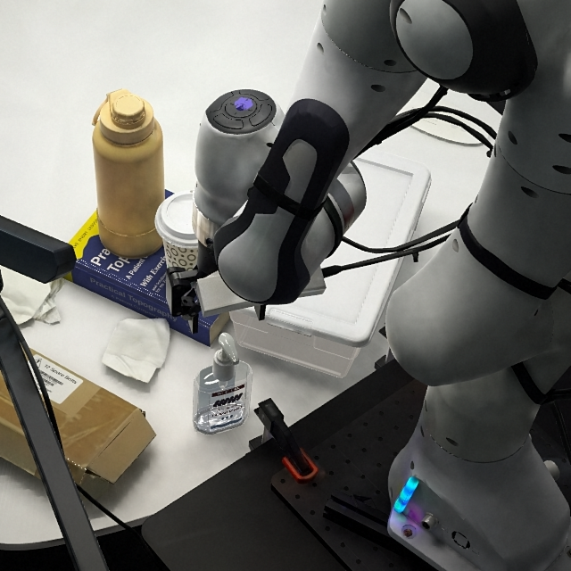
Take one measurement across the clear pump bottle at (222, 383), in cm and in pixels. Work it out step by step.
Actual size ≈ 7.5 cm
Opposite edges: (193, 382), (251, 385)
Apparent size = √((251 − 193)² + (385 − 382)²) = 58 px
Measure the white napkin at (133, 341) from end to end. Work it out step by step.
Actual size ≈ 8.1 cm
Opposite edges: (112, 333), (165, 355)
Apparent size = √((165 − 112)² + (355 − 333)²) = 57 px
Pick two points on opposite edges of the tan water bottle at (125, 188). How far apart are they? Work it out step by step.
Actual size ≈ 9.0 cm
Opposite edges: (96, 190), (164, 186)
Apparent size = √((164 − 96)² + (190 − 186)²) = 68 px
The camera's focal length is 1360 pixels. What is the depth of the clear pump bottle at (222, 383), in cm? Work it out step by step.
Distance from the camera = focal length × actual size ÷ apparent size = 1360 × 7.5 ÷ 58 = 175.9 cm
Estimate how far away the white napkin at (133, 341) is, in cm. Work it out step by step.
Distance from the camera = focal length × actual size ÷ apparent size = 1360 × 8.1 ÷ 57 = 193.3 cm
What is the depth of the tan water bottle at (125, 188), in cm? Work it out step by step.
Distance from the camera = focal length × actual size ÷ apparent size = 1360 × 9.0 ÷ 68 = 180.0 cm
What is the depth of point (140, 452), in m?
1.676
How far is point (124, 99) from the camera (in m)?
1.688
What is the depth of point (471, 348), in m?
1.167
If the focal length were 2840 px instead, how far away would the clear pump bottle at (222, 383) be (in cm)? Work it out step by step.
Distance from the camera = focal length × actual size ÷ apparent size = 2840 × 7.5 ÷ 58 = 367.2 cm
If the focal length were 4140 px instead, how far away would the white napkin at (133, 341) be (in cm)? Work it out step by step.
Distance from the camera = focal length × actual size ÷ apparent size = 4140 × 8.1 ÷ 57 = 588.3 cm
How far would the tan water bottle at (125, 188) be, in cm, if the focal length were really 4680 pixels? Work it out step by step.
Distance from the camera = focal length × actual size ÷ apparent size = 4680 × 9.0 ÷ 68 = 619.4 cm
